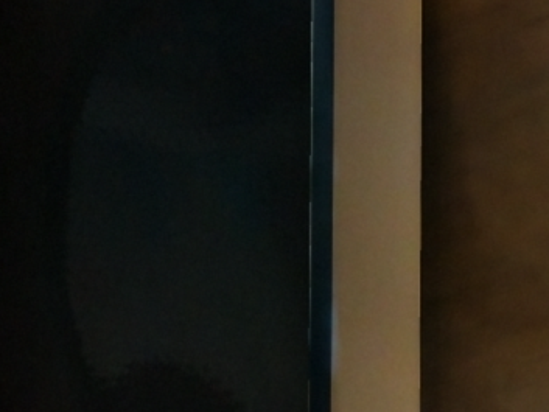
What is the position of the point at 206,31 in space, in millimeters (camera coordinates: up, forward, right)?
(20, 130, -8)

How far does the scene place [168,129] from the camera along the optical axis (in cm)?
13.1

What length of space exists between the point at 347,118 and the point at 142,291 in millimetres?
53

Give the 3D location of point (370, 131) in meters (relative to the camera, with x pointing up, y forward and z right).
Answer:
(0.006, 0.093, 0.008)

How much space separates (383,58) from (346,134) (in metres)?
0.01

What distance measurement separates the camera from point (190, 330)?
0.424ft

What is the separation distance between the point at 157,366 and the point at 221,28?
0.126 feet

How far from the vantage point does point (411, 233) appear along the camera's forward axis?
0.11m

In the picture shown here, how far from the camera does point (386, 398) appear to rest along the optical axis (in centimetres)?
9.9

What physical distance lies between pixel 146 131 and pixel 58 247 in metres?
0.02

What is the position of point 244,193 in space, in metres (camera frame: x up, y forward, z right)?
(0.001, 0.127, -0.003)

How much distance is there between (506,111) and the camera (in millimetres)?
120

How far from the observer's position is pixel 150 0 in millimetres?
133

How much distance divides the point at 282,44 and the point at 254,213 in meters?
0.02

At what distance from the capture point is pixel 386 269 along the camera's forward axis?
0.324ft

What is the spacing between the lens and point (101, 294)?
134 mm

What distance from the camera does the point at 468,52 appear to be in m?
0.12
